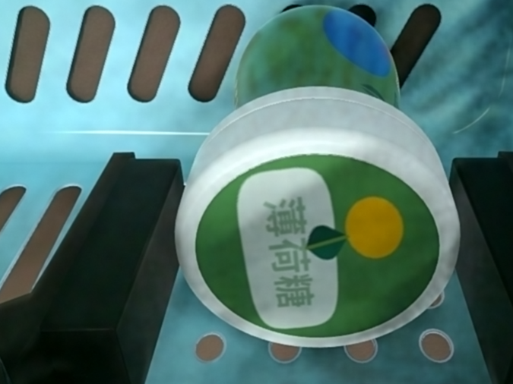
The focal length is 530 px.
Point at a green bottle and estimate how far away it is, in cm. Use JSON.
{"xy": [327, 247], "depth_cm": 9.9}
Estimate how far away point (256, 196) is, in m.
0.093
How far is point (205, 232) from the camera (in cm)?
9.7
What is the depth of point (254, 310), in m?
0.108
